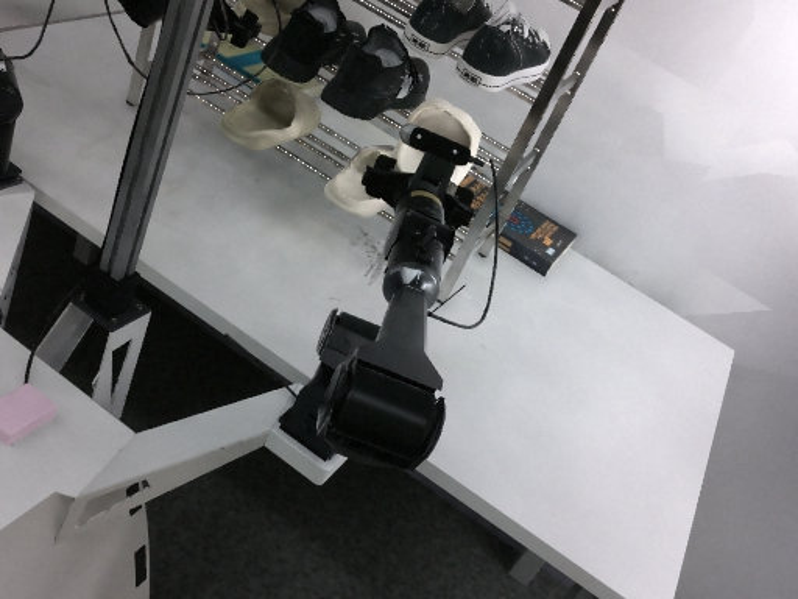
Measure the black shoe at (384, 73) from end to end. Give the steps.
Real size ~ 14.5 cm
Edge pixels: (343, 115), (408, 50)
Apparent size = sqrt((408 - 343)**2 + (115 - 50)**2) = 92 px
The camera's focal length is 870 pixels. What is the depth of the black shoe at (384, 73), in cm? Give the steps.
Depth = focal length * real size / apparent size = 870 * 14.5 / 92 = 137.1 cm
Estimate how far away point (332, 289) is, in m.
1.322
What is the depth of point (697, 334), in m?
1.696
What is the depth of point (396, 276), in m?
0.841
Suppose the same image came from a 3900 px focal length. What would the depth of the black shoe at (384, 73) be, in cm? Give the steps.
Depth = focal length * real size / apparent size = 3900 * 14.5 / 92 = 614.7 cm
